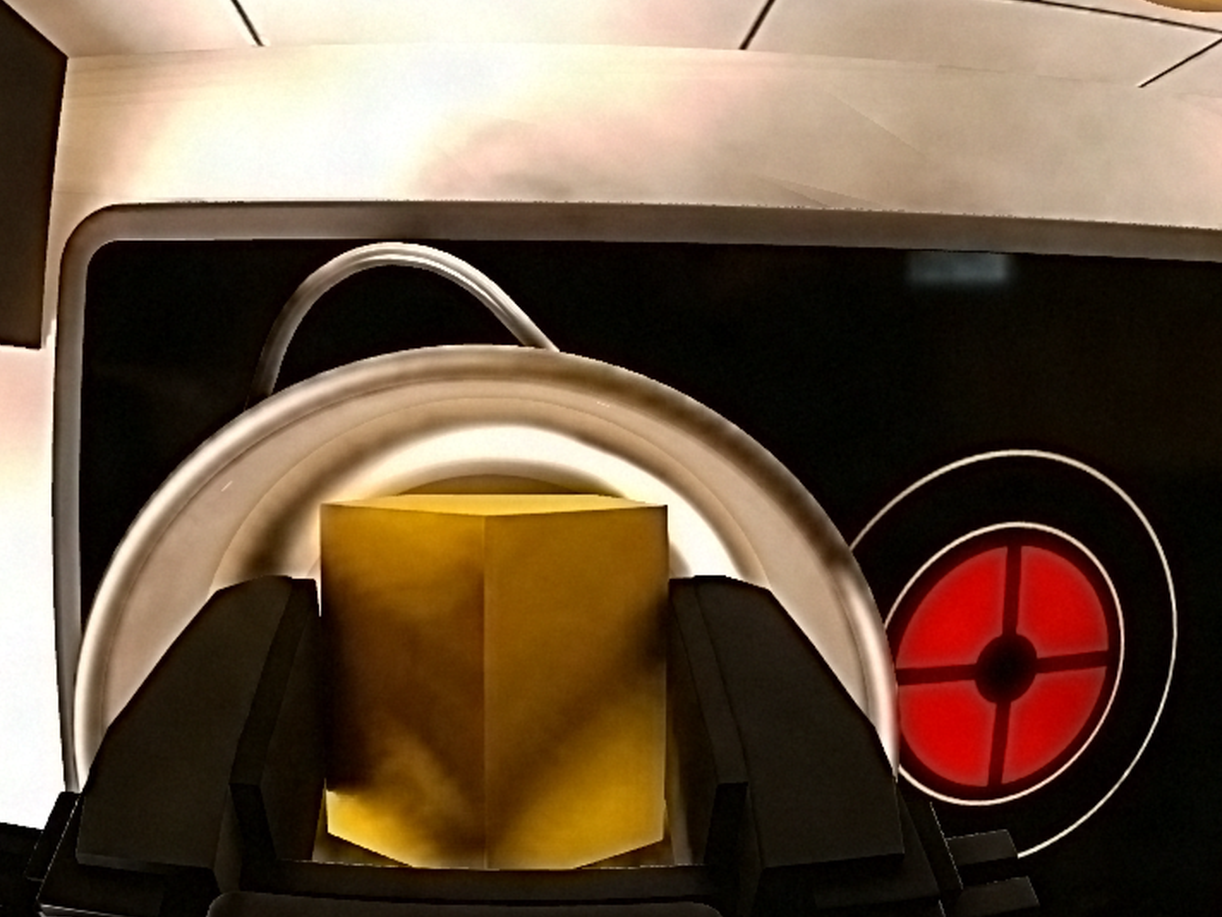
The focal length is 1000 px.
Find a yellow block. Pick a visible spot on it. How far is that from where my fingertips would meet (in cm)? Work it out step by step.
Where the fingertips would meet: pixel (494, 654), depth ~ 11.5 cm
Yellow block: pixel (488, 661), depth ~ 9.5 cm
Forward = object depth - fingertip depth = 9.5 - 11.5 = -2.0 cm
Right of the fingertips ~ 0.0 cm
Down from the fingertips ~ -0.6 cm
Total distance = sqrt(forward**2 + right**2 + down**2) = sqrt((-2.0)**2 + 0.0**2 + (-0.6)**2) = 2.1 cm
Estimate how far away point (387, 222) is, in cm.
19.1
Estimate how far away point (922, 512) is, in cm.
18.6
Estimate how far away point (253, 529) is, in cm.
18.0
